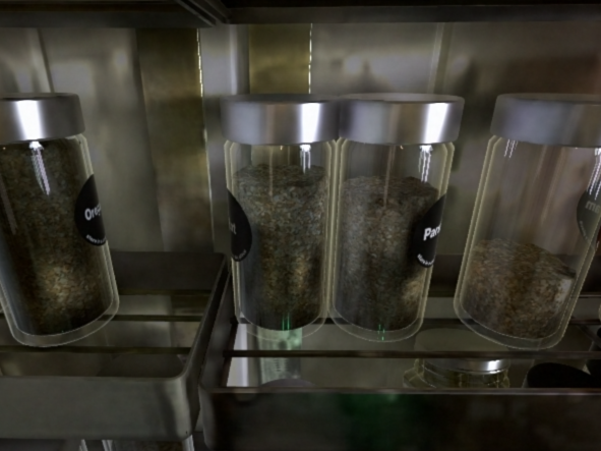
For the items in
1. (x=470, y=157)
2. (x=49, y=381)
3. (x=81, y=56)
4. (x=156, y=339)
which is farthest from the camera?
(x=156, y=339)

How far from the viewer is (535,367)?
179mm

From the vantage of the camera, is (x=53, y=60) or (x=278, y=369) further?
(x=278, y=369)

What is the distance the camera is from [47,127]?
4.44 inches

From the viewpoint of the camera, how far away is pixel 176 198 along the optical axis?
168mm

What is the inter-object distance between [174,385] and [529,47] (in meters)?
0.183

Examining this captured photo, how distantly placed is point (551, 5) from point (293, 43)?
0.099 meters

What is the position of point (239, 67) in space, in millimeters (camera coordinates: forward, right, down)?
(153, -26, -67)

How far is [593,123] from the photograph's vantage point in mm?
111

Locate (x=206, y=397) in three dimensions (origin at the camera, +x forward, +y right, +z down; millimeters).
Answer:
(102, -27, 49)

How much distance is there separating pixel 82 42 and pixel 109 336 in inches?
5.95

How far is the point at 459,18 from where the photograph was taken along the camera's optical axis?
14.4 centimetres

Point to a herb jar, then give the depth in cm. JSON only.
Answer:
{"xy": [298, 153], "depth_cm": 11.6}

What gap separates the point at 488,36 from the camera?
151mm

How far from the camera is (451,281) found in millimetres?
189

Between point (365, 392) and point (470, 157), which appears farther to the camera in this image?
point (470, 157)

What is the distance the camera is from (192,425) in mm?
114

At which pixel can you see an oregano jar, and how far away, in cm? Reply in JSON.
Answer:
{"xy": [56, 277], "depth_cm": 12.7}
